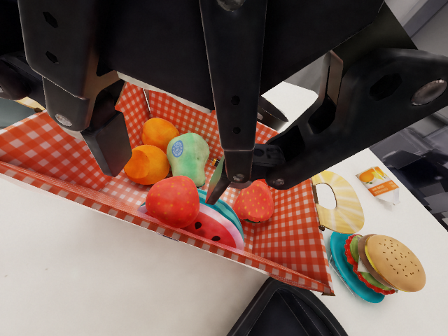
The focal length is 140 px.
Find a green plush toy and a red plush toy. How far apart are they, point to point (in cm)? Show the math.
Green plush toy: pixel (189, 153), depth ≈ 18.5 cm
Red plush toy: pixel (171, 208), depth ≈ 11.0 cm
Offset in the image plane ≈ 5.1 cm
Depth offset = 18.5 − 11.0 = 7.5 cm
Distance = √(offset in the image plane² + depth offset²) = √(5.1² + 7.5²) = 9.1 cm
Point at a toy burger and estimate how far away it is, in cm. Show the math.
Pixel: (368, 255)
Edge pixels: (385, 235), (385, 294)
Apparent size = 294 − 235 = 59 px
Real size ≈ 8.3 cm
Depth = focal length × real size / apparent size = 140 × 8.3 / 59 = 19.7 cm
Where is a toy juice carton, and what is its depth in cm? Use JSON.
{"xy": [384, 187], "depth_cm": 35.3}
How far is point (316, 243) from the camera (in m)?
0.129
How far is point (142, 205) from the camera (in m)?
0.158
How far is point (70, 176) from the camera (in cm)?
13.9
